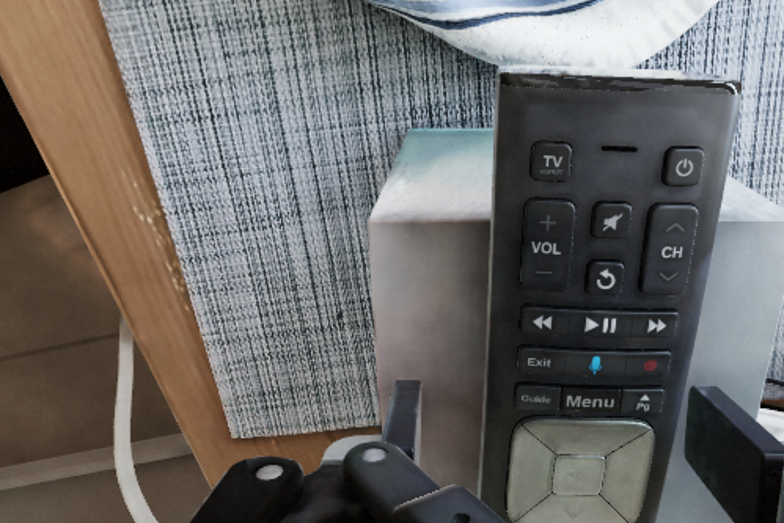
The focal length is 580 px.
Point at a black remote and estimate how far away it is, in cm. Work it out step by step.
Pixel: (566, 325)
Edge pixels: (487, 304), (700, 313)
Apparent span = √((700 - 487)² + (313 - 304)²) = 213 px
Actual span ≈ 4.8 cm
Depth = focal length × actual span / apparent span = 580 × 4.8 / 213 = 13.1 cm
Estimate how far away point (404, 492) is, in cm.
9.9
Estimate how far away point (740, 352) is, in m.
0.163
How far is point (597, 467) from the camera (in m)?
0.143
